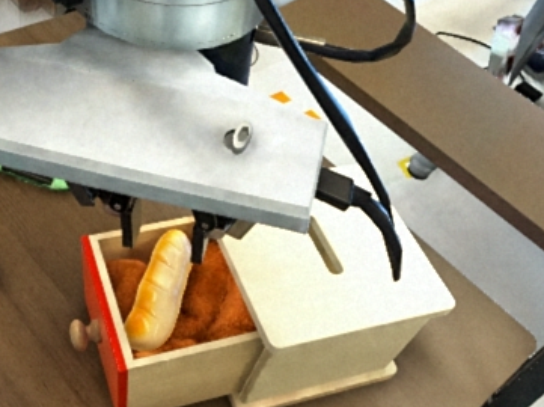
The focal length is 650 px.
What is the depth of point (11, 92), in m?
0.229
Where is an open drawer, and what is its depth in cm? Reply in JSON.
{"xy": [163, 380], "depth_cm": 45.0}
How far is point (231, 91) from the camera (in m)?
0.229
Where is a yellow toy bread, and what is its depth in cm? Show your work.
Location: (171, 253)
Endpoints: (140, 283), (180, 299)
Span in pixels = √((180 - 140)² + (299 - 283)²) = 43 px
Physical span ≈ 3.1 cm
Depth = focal length · physical span / span in pixels = 650 · 3.1 / 43 = 46.9 cm
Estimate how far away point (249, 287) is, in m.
0.445
